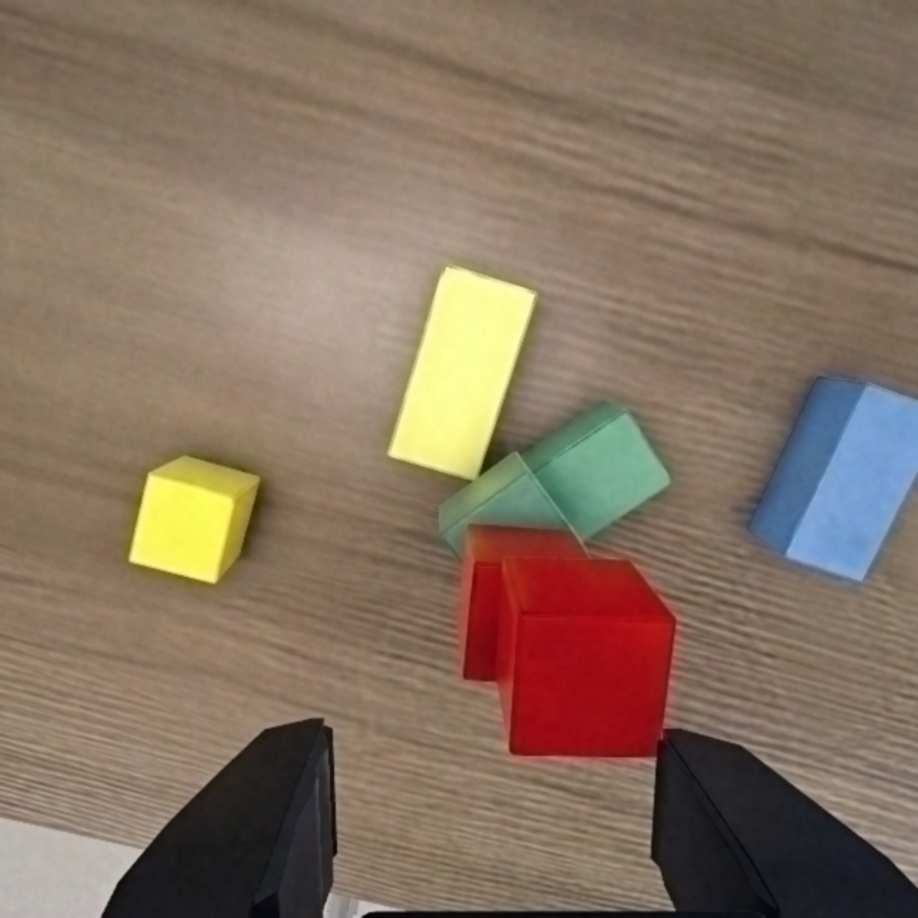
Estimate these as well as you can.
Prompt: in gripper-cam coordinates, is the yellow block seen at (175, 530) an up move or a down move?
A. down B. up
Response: B.

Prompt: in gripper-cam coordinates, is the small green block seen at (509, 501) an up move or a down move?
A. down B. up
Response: B.

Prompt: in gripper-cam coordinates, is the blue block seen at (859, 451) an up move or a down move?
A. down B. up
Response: B.

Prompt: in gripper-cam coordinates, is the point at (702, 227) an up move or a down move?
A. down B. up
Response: B.

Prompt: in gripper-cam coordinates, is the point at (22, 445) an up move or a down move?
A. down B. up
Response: B.

